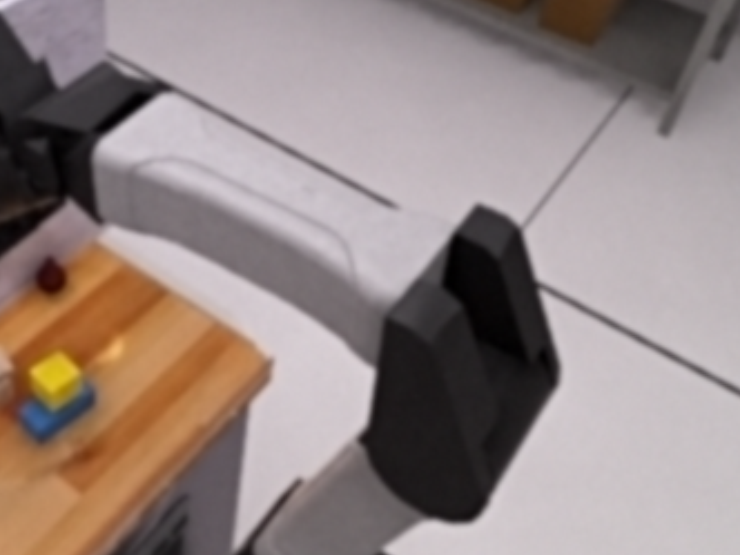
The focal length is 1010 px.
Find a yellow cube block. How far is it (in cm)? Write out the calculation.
Pixel: (61, 382)
Edges: (36, 394), (76, 367)
Size in the image = sqrt((76 - 36)**2 + (394 - 367)**2) = 48 px
Actual size ~ 4.2 cm
Distance from the camera = focal length * actual size / size in the image = 1010 * 4.2 / 48 = 88.4 cm
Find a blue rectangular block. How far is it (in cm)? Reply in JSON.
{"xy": [34, 417], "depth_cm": 88.7}
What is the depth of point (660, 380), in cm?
190.7
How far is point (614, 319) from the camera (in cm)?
200.9
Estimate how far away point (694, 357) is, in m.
1.950
